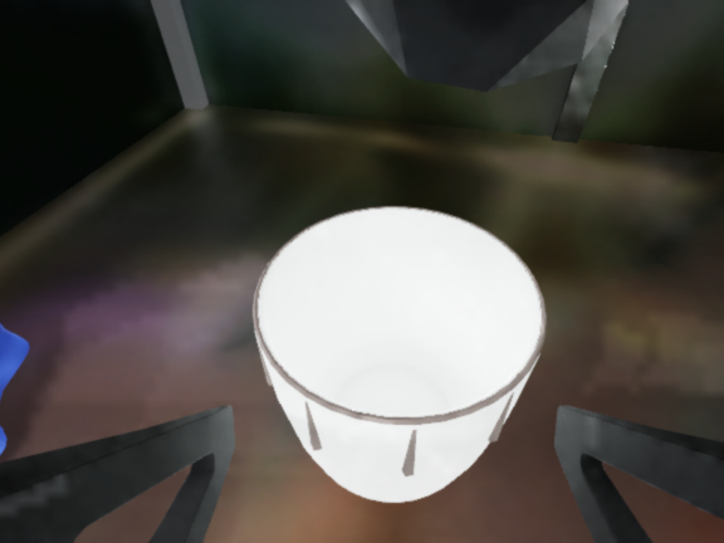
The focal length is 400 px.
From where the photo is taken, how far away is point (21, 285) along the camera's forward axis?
0.233 m

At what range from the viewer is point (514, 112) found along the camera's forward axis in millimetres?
353

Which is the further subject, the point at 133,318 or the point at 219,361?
the point at 133,318

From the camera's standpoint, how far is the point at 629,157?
32.9cm

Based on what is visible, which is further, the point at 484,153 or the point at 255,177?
the point at 484,153

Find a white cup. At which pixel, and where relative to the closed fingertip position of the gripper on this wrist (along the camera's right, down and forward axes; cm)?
(421, 311), offset (1.5, -3.0, 4.6)

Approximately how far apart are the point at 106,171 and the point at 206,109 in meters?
0.130

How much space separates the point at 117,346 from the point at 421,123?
12.10 inches

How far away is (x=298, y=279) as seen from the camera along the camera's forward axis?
0.134 m

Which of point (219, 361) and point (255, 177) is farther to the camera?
point (255, 177)

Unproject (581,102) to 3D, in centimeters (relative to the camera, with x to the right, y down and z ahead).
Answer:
(18.2, -14.0, 32.7)

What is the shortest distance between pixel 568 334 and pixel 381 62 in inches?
10.97

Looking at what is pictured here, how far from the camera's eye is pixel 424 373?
0.176 metres

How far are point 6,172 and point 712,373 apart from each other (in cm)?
41.0

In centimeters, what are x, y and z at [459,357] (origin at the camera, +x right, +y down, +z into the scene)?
(4.0, 3.5, 16.2)

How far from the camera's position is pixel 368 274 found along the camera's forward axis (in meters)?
0.156

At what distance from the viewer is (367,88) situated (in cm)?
37.2

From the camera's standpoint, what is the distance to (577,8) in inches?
0.61
